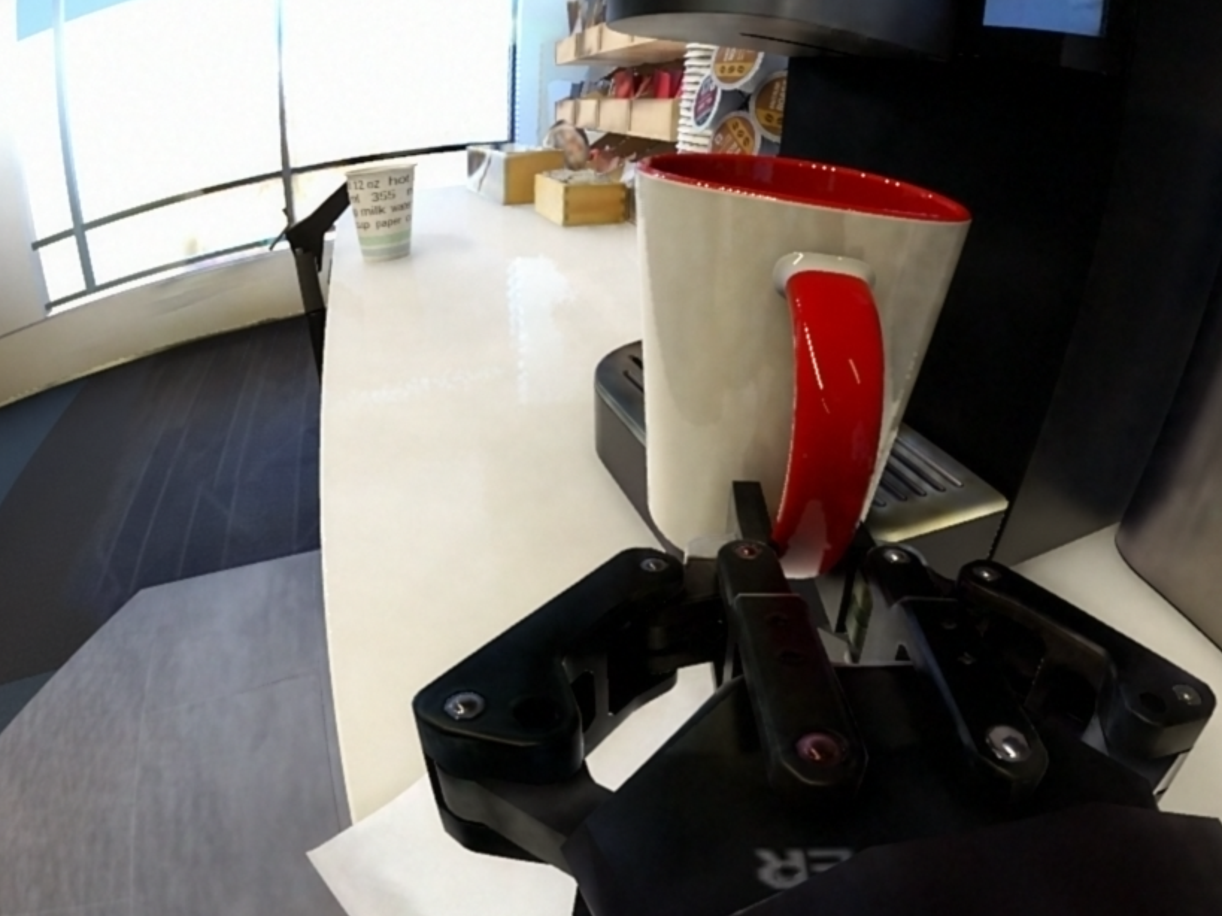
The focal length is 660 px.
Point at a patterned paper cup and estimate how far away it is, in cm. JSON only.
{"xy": [385, 237], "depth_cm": 64.5}
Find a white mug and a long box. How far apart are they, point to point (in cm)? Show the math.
White mug: pixel (843, 324), depth ≈ 11.7 cm
Long box: pixel (485, 175), depth ≈ 105.3 cm
Difference in the image plane ≈ 76.5 cm
Depth difference = 105.3 - 11.7 = 93.6 cm
Straight-line distance = √(difference in the image plane² + depth difference²) = √(76.5² + 93.6²) = 120.9 cm
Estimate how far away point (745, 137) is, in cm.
38.2
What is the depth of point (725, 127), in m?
0.39
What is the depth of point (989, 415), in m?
0.24
